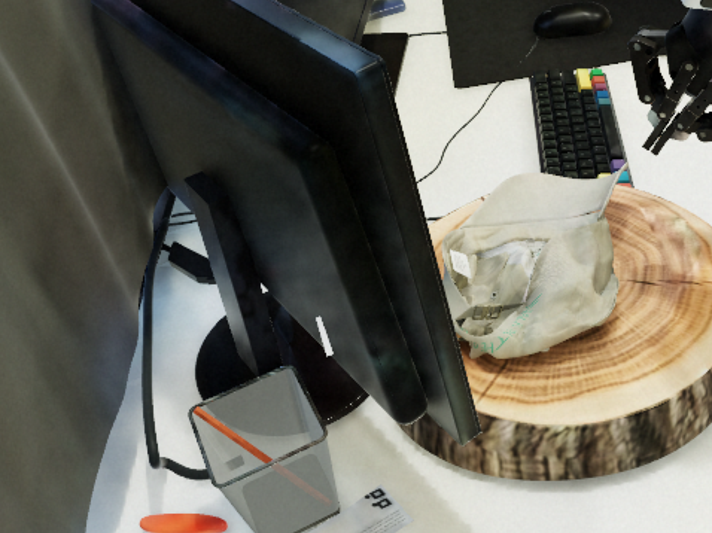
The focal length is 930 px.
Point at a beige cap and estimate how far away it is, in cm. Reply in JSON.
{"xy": [538, 238], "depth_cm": 91.5}
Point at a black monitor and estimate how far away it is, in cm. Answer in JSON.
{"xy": [215, 84], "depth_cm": 67.5}
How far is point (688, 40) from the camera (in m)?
0.686
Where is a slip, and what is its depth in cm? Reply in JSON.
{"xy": [370, 512], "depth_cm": 78.7}
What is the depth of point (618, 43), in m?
1.332
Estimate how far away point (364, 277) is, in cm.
63.1
